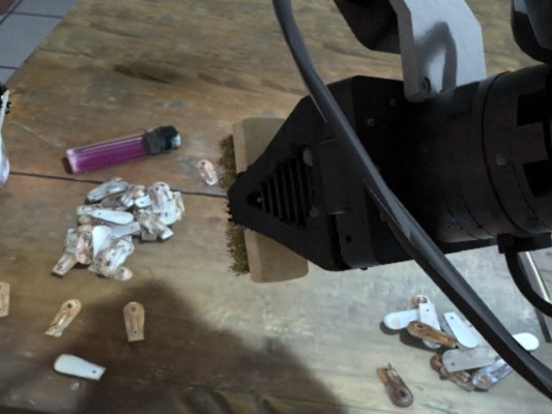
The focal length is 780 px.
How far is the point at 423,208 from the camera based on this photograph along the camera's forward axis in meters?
0.274

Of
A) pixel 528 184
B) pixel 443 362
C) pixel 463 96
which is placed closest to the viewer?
pixel 528 184

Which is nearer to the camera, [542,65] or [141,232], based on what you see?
[542,65]

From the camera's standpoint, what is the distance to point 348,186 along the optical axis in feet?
0.868

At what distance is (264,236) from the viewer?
346 millimetres

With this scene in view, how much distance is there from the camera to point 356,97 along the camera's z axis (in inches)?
10.31

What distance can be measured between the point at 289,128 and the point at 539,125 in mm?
98

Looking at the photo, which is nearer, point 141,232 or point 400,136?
point 400,136

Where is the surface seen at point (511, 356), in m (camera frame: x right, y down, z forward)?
(0.054, 0.034, 0.179)

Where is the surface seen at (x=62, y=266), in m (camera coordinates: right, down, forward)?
(-0.129, 0.036, 0.467)

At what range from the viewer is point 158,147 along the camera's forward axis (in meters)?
0.552

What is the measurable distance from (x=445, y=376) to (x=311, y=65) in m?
0.247

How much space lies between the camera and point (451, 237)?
283 mm

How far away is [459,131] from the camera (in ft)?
0.852

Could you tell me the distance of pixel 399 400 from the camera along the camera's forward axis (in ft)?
1.328

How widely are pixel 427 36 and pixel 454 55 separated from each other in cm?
1.8

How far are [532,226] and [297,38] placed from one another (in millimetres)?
102
